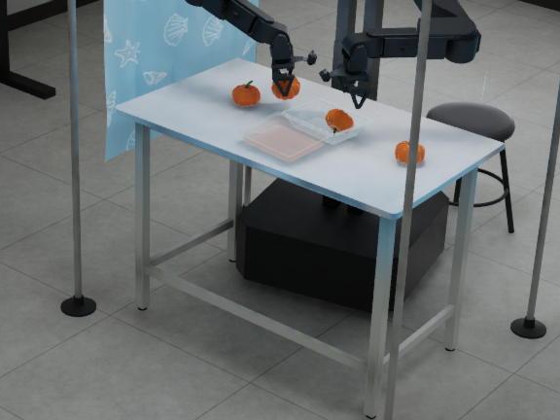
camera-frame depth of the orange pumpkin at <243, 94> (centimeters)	463
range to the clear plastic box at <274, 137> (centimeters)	444
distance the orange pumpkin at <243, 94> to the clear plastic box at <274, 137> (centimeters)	26
